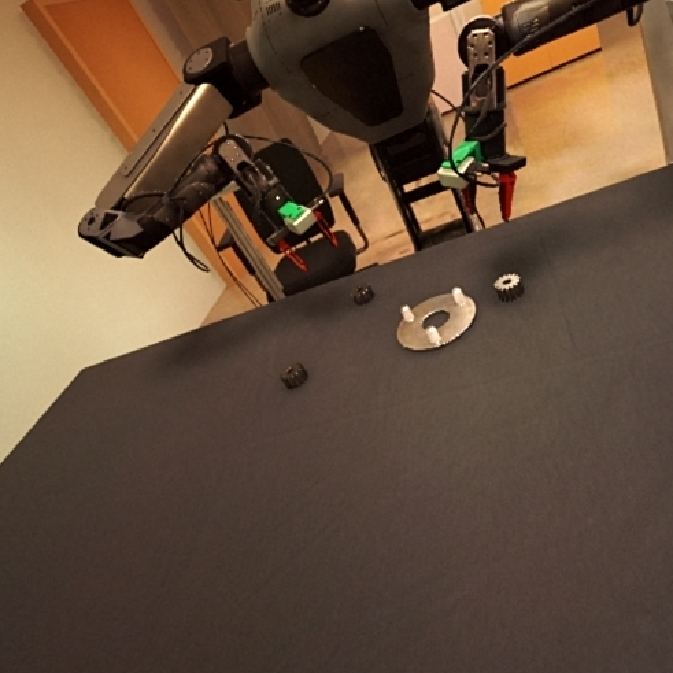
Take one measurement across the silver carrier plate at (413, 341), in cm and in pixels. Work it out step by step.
True span: about 13.7 cm
Opposite edges: (397, 335), (476, 309)
Span in the image = sqrt((476 - 397)^2 + (335 - 309)^2) = 83 px
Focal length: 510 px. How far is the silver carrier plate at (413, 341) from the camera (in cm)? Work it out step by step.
Distance = focal length * true span / span in the image = 510 * 13.7 / 83 = 84.2 cm
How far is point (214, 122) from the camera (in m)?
0.965
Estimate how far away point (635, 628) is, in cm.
39.9
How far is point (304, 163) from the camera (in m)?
2.367
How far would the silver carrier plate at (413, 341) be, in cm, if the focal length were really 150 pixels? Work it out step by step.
Distance = focal length * true span / span in the image = 150 * 13.7 / 83 = 24.8 cm
